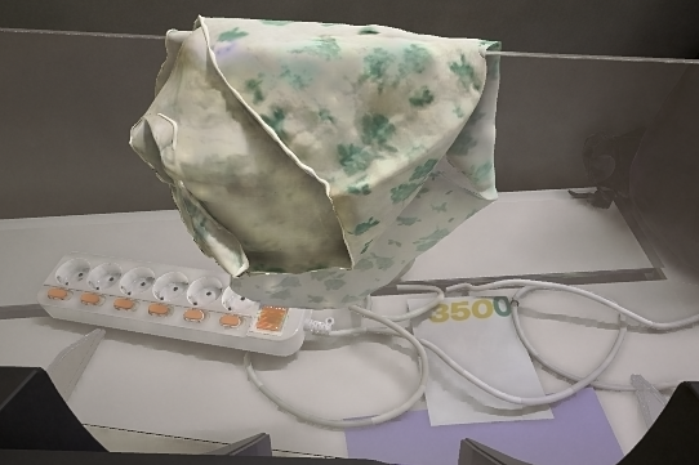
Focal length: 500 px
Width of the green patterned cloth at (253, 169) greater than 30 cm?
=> No.
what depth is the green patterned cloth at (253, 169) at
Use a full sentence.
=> The distance between the lens and the green patterned cloth at (253, 169) is 20.4 cm.
